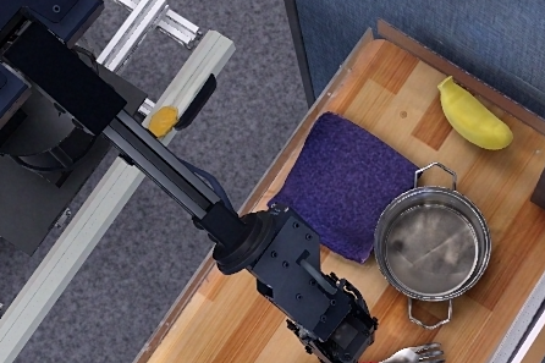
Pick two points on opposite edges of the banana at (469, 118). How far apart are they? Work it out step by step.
Physical span ≈ 3.2 cm
Edge pixels: (458, 132), (482, 104)
Apparent span = √((482 - 458)² + (132 - 104)²) = 37 px
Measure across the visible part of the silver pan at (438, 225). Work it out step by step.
Physical span ≈ 10.2 cm
Edge pixels: (383, 275), (483, 215)
Apparent span = √((483 - 383)² + (275 - 215)²) = 117 px
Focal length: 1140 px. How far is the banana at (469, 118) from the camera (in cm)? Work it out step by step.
Depth = focal length · physical span / apparent span = 1140 · 3.2 / 37 = 98.6 cm
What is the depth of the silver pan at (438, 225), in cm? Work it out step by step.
Depth = focal length · physical span / apparent span = 1140 · 10.2 / 117 = 99.4 cm
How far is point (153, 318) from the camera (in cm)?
160.9
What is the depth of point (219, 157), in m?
1.655
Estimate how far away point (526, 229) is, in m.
1.018
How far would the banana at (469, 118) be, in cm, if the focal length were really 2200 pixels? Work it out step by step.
Depth = focal length · physical span / apparent span = 2200 · 3.2 / 37 = 190.3 cm
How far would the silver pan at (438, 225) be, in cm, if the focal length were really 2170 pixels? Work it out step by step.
Depth = focal length · physical span / apparent span = 2170 · 10.2 / 117 = 189.2 cm
